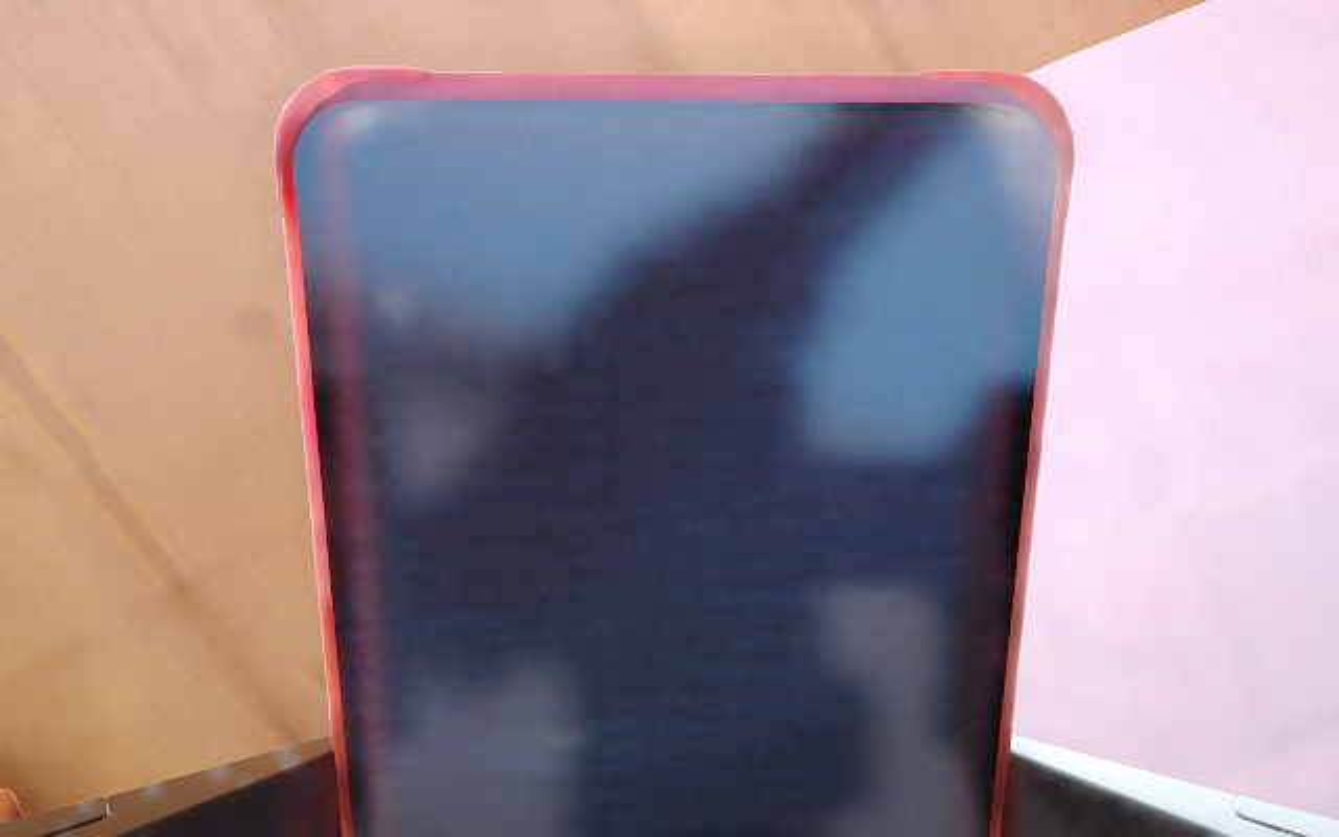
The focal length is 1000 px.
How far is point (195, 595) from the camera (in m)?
0.185
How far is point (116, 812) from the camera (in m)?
0.084
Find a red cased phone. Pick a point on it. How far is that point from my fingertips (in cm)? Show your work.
Where the fingertips would meet: at (685, 762), depth ≈ 12.6 cm
Red cased phone: at (708, 486), depth ≈ 10.3 cm
Ahead = object depth - fingertip depth = 10.3 - 12.6 = -2.3 cm
Right of the fingertips ≈ 0.2 cm
Down from the fingertips ≈ -3.6 cm
Distance = √(ahead² + right² + down²) = √((-2.3)² + 0.2² + (-3.6)²) = 4.3 cm
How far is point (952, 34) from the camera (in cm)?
16.0
